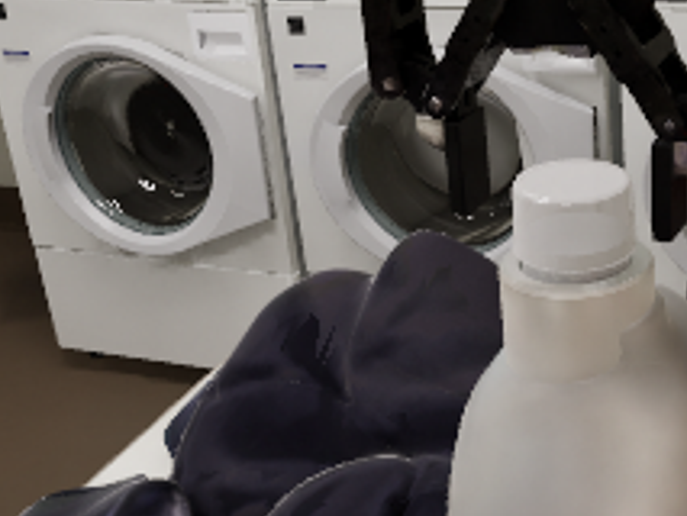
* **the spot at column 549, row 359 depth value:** 41.7 cm
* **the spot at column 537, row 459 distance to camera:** 41.6 cm
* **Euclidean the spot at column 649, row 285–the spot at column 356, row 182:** 199.0 cm
